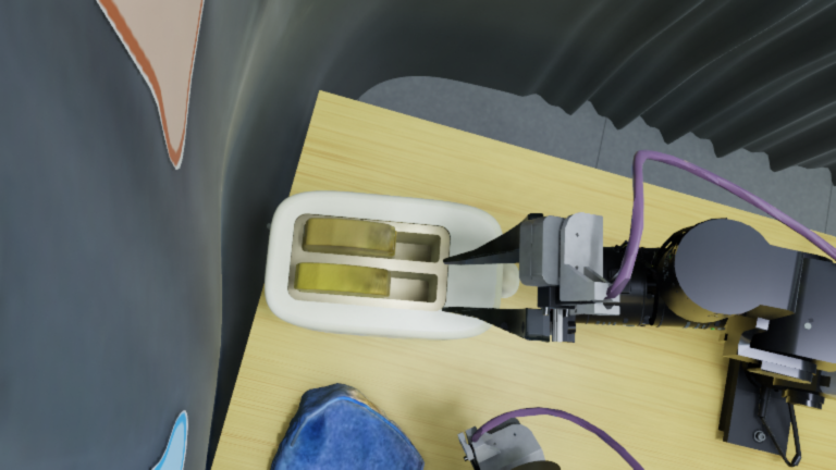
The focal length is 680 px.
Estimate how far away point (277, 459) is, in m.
0.735
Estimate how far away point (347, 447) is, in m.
0.760
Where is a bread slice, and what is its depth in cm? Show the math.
Position in the image: (318, 280)
Edge pixels: (295, 276), (390, 283)
Span in the image = sqrt((390 - 295)^2 + (283 - 276)^2) = 95 px
True span: about 8.6 cm
Distance = focal length * true span / span in the image = 680 * 8.6 / 95 = 61.6 cm
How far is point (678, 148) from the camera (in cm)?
168.4
